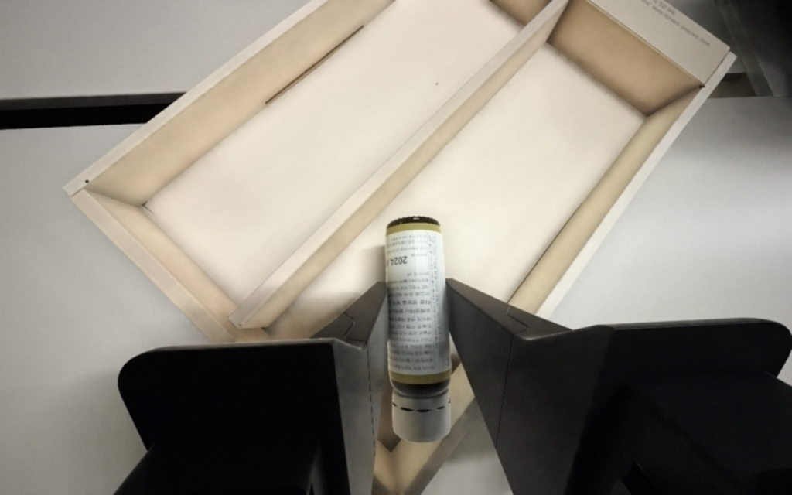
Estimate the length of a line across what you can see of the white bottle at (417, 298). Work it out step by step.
Real size ≈ 6.3 cm
Edges: (414, 216), (421, 397)
Size in the image = √((421 − 414)² + (397 − 216)²) = 181 px
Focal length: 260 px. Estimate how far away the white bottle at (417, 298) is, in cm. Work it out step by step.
Distance from the camera = focal length × real size / size in the image = 260 × 6.3 / 181 = 9.0 cm
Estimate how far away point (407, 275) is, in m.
0.094
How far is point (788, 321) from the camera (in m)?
0.144
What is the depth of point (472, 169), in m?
0.147
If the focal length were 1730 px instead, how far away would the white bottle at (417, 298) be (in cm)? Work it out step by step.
Distance from the camera = focal length × real size / size in the image = 1730 × 6.3 / 181 = 60.2 cm
